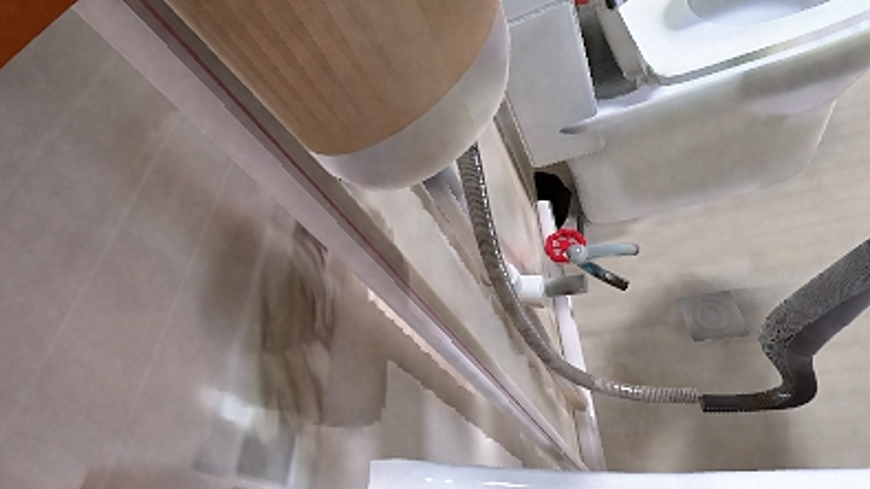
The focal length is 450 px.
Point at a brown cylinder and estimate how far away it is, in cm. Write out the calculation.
Position in the image: (410, 161)
Opposite edges: (352, 182), (508, 52)
Size in pixels = √((508 - 352)² + (182 - 52)²) = 203 px
Physical size ≈ 4.9 cm
Depth = focal length × physical size / size in pixels = 450 × 4.9 / 203 = 10.9 cm
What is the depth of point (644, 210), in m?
1.136
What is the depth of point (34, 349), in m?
0.108
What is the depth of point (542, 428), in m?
0.396
